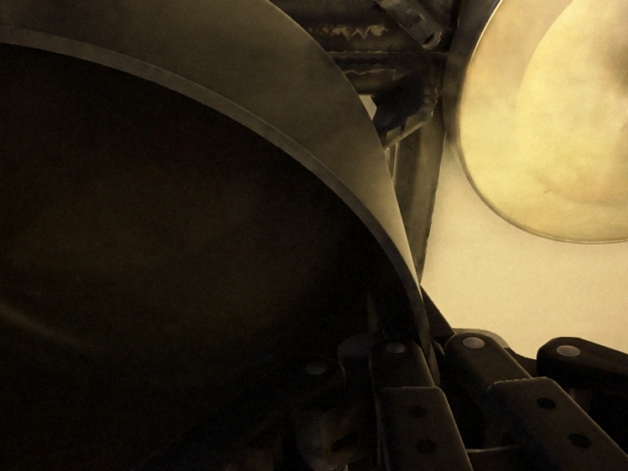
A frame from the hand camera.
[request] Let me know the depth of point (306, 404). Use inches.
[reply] about 4.3 in
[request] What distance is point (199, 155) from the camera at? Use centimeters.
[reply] about 19.7 cm
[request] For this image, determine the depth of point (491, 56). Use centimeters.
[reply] about 20.3 cm
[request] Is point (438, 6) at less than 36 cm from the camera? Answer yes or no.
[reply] yes
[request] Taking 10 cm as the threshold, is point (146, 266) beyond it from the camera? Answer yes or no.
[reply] yes
